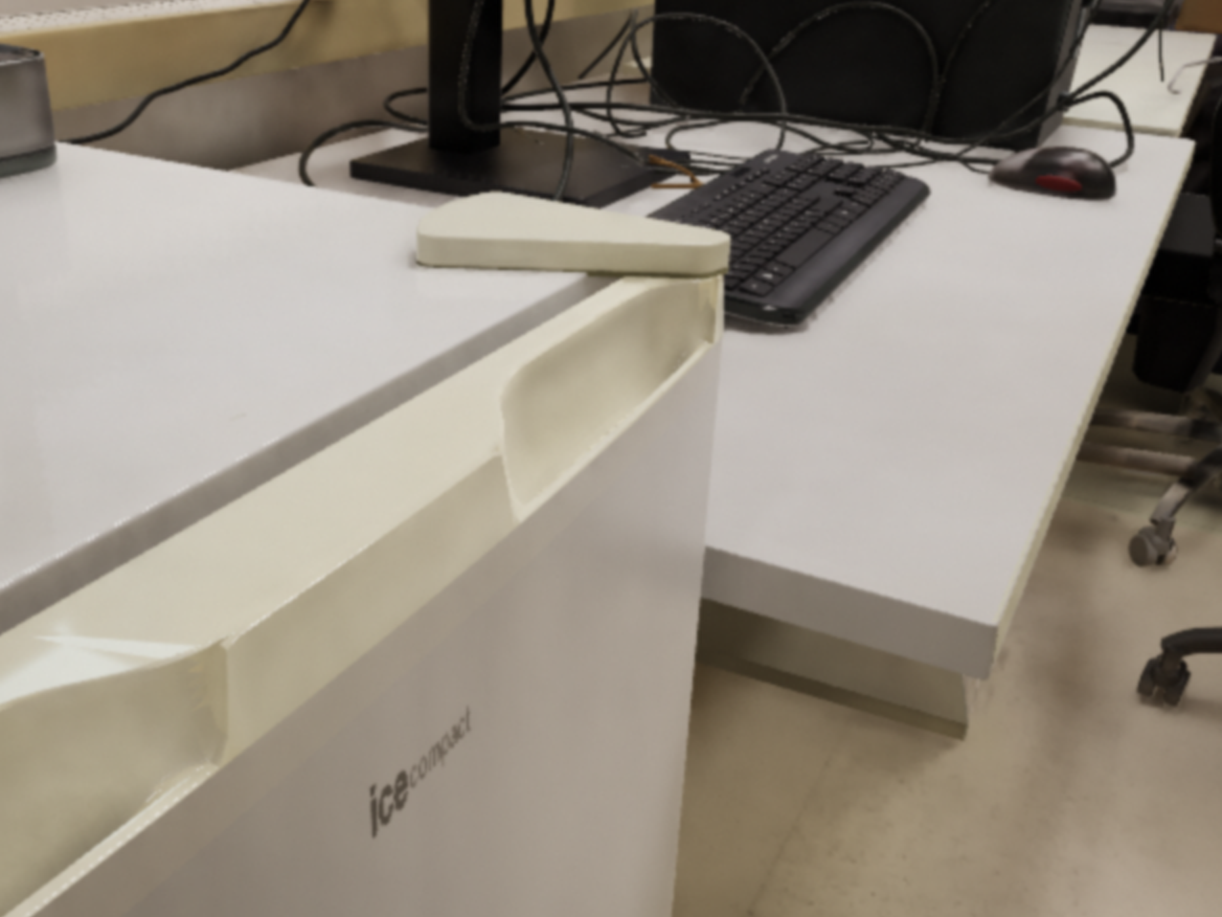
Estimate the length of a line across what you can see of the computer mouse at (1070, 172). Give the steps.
Real size ≈ 10.5 cm
Edge pixels: (998, 162), (1114, 179)
Size in pixels = √((1114 - 998)² + (179 - 162)²) = 117 px
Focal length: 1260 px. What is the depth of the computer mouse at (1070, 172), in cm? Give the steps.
Distance = focal length · real size / size in pixels = 1260 · 10.5 / 117 = 113.1 cm
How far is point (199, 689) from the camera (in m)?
0.23
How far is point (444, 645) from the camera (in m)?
0.30
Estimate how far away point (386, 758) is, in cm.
29.0
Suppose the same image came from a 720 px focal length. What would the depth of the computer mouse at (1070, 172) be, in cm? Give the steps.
Distance = focal length · real size / size in pixels = 720 · 10.5 / 117 = 64.6 cm
